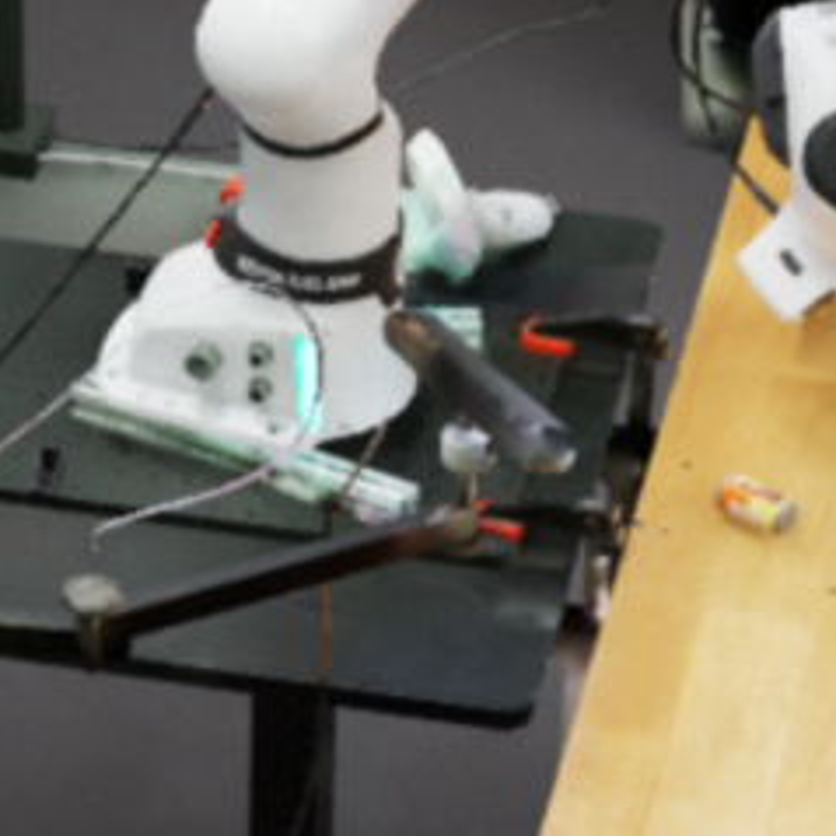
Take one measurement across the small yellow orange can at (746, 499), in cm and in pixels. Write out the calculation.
Physical span ≈ 5.9 cm
Edge pixels: (717, 486), (793, 521)
Span in pixels = √((793 - 717)² + (521 - 486)²) = 84 px
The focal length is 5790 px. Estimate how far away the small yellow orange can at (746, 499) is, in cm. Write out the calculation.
Distance = focal length · physical span / span in pixels = 5790 · 5.9 / 84 = 406.7 cm
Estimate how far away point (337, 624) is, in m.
3.962
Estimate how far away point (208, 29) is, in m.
3.826
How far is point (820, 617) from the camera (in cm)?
397.5
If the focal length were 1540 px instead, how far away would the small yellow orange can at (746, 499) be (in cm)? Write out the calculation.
Distance = focal length · physical span / span in pixels = 1540 · 5.9 / 84 = 108.2 cm
